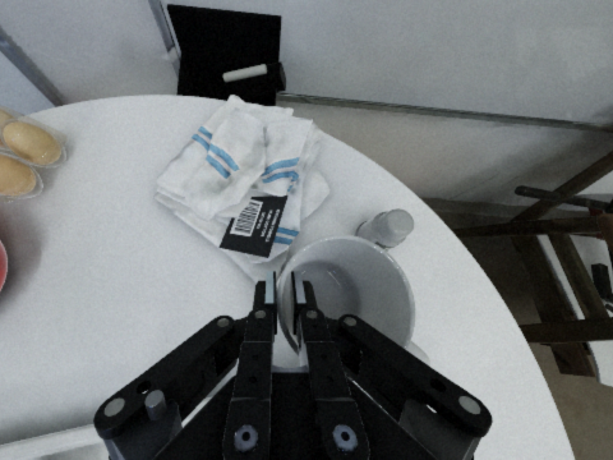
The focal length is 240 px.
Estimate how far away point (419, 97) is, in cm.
55.7
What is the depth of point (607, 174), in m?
0.57
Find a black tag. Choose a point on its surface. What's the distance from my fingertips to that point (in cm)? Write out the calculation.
Where the fingertips would meet: at (283, 283), depth ≈ 16.4 cm
Black tag: at (248, 224), depth ≈ 25.6 cm
Forward = object depth − fingertip depth = 25.6 − 16.4 = 9.2 cm
Right of the fingertips ≈ -3.4 cm
Down from the fingertips ≈ -4.2 cm
Total distance = √(forward² + right² + down²) = √(9.2² + (-3.4)² + (-4.2)²) = 10.7 cm
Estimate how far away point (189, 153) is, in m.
0.29
